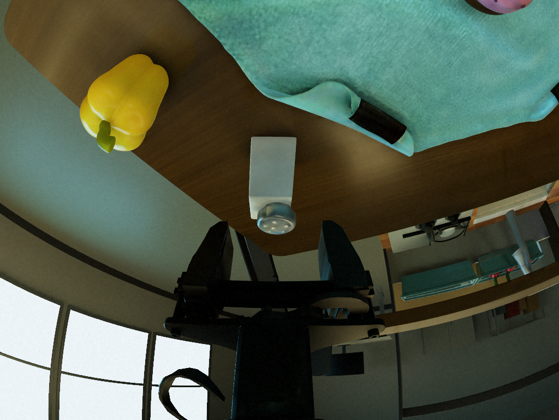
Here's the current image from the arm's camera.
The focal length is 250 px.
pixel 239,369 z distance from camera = 3.1 inches
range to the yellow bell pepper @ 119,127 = 4.4 inches
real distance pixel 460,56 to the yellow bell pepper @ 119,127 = 8.3 inches
